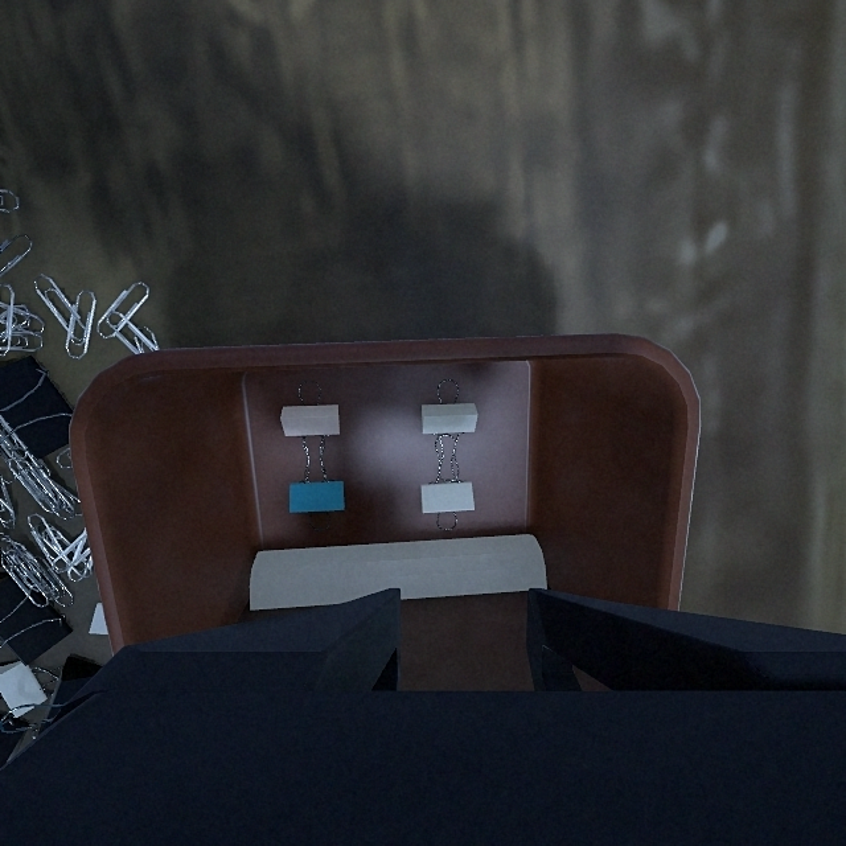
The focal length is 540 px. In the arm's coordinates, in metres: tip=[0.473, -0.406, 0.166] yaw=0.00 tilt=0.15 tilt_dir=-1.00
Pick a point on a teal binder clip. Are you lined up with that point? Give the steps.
Teal binder clip: at (302, 499)
Spot straight below the gripper: (425, 467)
Error right in the picture: about -0.047 m
Error up in the picture: about -0.009 m
Picture right, in the arm's axes = (cos(yaw), sin(yaw)) = (cos(0.00), sin(0.00)) = (1.000, 0.000)
Picture up, in the arm's axes = (-sin(yaw), cos(yaw)) = (0.000, 1.000)
Move = error right * picture right + error up * picture up = -0.047 * (1.000, 0.000) + (-0.009) * (0.000, 1.000) = (-0.047, -0.009) m
Goal = tip + move = (0.473, -0.406) + (-0.047, -0.009) = (0.426, -0.415) m
Distance to move = sqrt((-0.047)^2 + (-0.009)^2) = 0.048 m
Lined up (within 0.02 m)? 0.048 >= 0.02, so no
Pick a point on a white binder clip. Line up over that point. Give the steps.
White binder clip: at (461, 418)
Spot straight below the gripper: (425, 467)
Error right in the picture: about 0.013 m
Error up in the picture: about 0.022 m
Picture right, in the arm's axes = (cos(yaw), sin(yaw)) = (cos(0.00), sin(0.00)) = (1.000, 0.000)
Picture up, in the arm's axes = (-sin(yaw), cos(yaw)) = (0.000, 1.000)
Move = error right * picture right + error up * picture up = 0.013 * (1.000, 0.000) + 0.022 * (0.000, 1.000) = (0.013, 0.022) m
Goal = tip + move = (0.473, -0.406) + (0.013, 0.022) = (0.486, -0.384) m
Distance to move = sqrt(0.013^2 + 0.022^2) = 0.026 m
Lined up already (within 0.02 m)? 0.026 >= 0.02, so no
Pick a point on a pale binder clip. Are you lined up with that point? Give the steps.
Pale binder clip: at (313, 423)
Spot straight below the gripper: (425, 467)
Error right in the picture: about -0.041 m
Error up in the picture: about 0.021 m
Picture right, in the arm's axes = (cos(yaw), sin(yaw)) = (cos(0.00), sin(0.00)) = (1.000, 0.000)
Picture up, in the arm's axes = (-sin(yaw), cos(yaw)) = (0.000, 1.000)
Move = error right * picture right + error up * picture up = -0.041 * (1.000, 0.000) + 0.021 * (0.000, 1.000) = (-0.041, 0.021) m
Goal = tip + move = (0.473, -0.406) + (-0.041, 0.021) = (0.432, -0.385) m
Distance to move = sqrt((-0.041)^2 + 0.021^2) = 0.046 m
Lined up (within 0.02 m)? 0.046 >= 0.02, so no
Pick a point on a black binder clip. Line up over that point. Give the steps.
Black binder clip: at (27, 395)
Spot straight below the gripper: (425, 467)
Error right in the picture: about -0.137 m
Error up in the picture: about 0.033 m
Picture right, in the arm's axes = (cos(yaw), sin(yaw)) = (cos(0.00), sin(0.00)) = (1.000, 0.000)
Picture up, in the arm's axes = (-sin(yaw), cos(yaw)) = (0.000, 1.000)
Move = error right * picture right + error up * picture up = -0.137 * (1.000, 0.000) + 0.033 * (0.000, 1.000) = (-0.137, 0.033) m
Goal = tip + move = (0.473, -0.406) + (-0.137, 0.033) = (0.336, -0.373) m
Distance to move = sqrt((-0.137)^2 + 0.033^2) = 0.141 m
Lined up already (within 0.02 m)? 0.141 >= 0.02, so no
